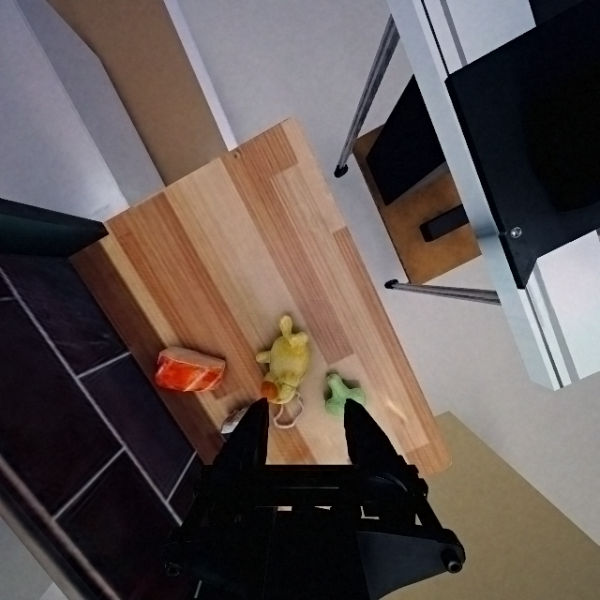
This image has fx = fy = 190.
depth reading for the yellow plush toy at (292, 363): 16 cm
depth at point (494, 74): 15 cm
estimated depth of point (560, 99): 13 cm
